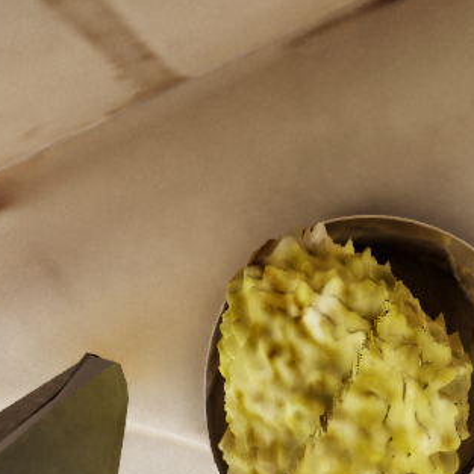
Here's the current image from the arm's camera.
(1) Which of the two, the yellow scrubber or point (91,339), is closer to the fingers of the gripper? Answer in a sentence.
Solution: From the fingertips, the nearer of the yellow scrubber and point (91,339) is the yellow scrubber.
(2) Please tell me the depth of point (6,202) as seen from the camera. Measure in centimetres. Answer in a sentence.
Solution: From where the picture was taken, point (6,202) is about 22.3 cm away.
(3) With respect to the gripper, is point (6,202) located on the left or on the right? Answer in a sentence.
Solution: To bring the tool in line with point (6,202), nudge it left.
